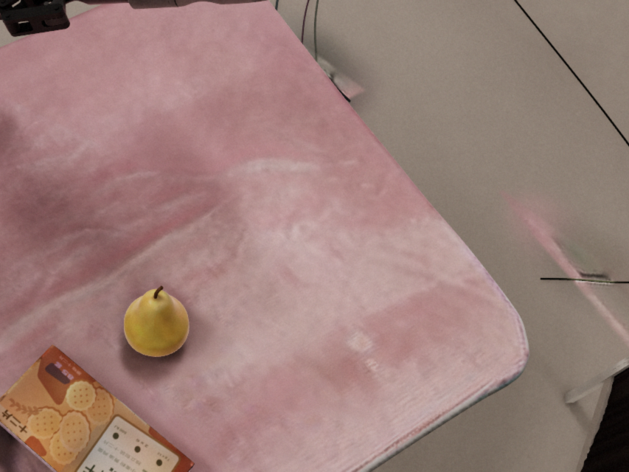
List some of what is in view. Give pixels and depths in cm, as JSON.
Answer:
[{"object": "yellow pear", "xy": [145, 317], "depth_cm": 91.0}]

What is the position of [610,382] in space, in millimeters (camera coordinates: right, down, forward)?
(552, 273, 1594)

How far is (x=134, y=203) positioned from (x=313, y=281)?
0.240 meters

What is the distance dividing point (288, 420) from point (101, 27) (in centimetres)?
58.4

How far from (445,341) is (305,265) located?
193 millimetres

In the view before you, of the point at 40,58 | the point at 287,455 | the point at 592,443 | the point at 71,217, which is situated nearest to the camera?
the point at 287,455

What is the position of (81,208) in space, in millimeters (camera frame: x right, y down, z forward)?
(-283, -34, 1028)

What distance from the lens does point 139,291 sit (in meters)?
0.995

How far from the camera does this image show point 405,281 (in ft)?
3.483

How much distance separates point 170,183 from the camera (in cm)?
106.3

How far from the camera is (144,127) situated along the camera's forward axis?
109.1cm

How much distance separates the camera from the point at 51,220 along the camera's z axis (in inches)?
39.92

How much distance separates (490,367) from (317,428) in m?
0.228

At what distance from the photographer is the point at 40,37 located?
1122 millimetres

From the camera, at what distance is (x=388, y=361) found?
1.013m

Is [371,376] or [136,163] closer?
[371,376]

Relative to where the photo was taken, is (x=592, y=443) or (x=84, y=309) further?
(x=592, y=443)

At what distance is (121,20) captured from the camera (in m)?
1.156
